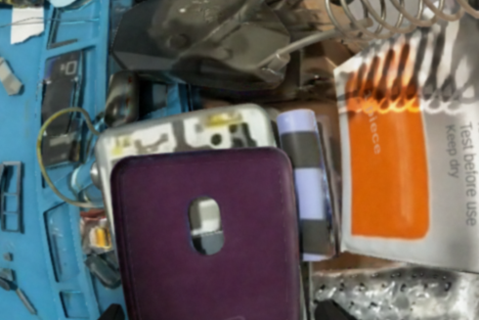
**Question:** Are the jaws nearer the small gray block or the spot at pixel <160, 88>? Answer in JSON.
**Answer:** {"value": "small gray block"}

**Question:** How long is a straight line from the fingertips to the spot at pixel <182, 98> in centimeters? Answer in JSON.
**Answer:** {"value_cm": 9.8}

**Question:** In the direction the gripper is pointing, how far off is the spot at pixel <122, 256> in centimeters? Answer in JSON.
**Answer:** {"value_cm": 0.8}

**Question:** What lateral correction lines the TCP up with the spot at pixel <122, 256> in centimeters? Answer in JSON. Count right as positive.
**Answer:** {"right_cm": -4.0}

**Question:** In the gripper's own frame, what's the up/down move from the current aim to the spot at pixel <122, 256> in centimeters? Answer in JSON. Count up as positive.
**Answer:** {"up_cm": 2.6}

